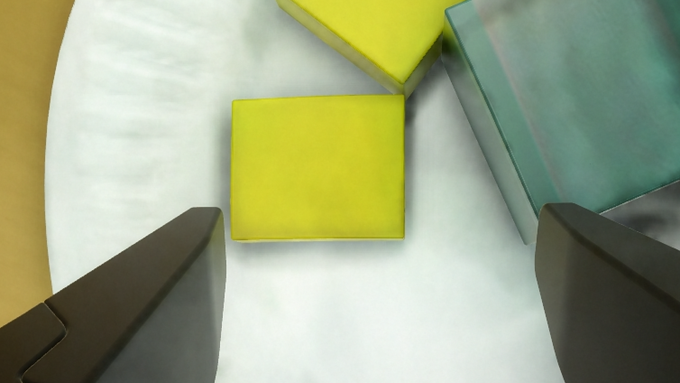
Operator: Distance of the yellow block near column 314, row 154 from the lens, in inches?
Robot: 6.2 inches.
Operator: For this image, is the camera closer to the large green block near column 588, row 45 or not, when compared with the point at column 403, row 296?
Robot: Yes.
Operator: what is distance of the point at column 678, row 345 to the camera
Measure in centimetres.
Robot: 7.6 centimetres.
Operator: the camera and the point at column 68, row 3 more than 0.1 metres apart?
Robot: Yes.
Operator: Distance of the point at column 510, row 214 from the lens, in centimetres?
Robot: 16.2 centimetres.
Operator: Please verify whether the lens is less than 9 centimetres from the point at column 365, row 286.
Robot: No.
